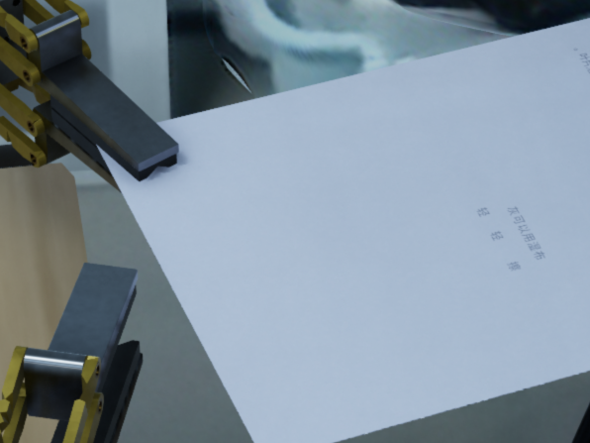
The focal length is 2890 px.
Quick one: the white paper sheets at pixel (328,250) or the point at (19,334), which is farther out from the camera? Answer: the point at (19,334)
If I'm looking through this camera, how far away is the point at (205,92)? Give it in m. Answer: 2.93 m
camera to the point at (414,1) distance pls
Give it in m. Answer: 2.63 m
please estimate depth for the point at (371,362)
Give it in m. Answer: 1.15 m
